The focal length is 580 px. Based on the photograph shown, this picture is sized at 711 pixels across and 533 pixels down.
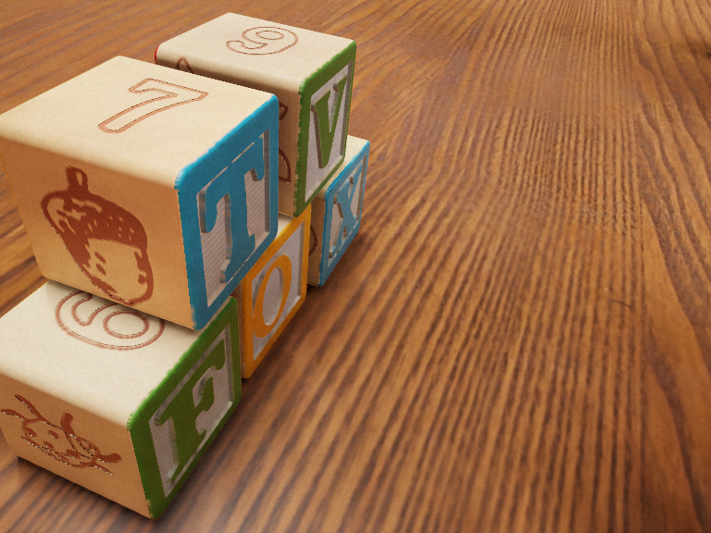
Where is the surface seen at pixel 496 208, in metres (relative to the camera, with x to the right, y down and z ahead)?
(0.046, -0.019, 0.186)

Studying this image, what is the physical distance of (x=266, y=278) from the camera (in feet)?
0.37

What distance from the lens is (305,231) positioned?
128mm

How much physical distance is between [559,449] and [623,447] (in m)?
0.01

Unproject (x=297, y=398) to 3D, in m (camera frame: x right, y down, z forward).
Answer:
(-0.012, 0.028, 0.121)

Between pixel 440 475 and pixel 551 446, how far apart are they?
2.5 cm

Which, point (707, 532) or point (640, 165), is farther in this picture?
point (640, 165)

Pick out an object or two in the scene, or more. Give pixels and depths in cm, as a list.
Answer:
- acorn alphabet block (130, 211): 7.9 cm

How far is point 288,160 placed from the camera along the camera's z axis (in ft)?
0.36

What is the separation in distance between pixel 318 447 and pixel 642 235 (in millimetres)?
128

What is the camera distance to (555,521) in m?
0.11

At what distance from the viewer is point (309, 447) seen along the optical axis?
113 millimetres

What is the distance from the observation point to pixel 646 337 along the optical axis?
14.6 cm

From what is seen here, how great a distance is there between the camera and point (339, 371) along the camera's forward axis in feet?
0.42

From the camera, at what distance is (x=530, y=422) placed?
0.402 ft

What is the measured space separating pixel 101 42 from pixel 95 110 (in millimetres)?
210

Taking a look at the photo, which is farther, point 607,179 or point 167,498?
point 607,179

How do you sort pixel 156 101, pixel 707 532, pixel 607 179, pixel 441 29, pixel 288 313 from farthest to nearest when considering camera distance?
pixel 441 29, pixel 607 179, pixel 288 313, pixel 707 532, pixel 156 101
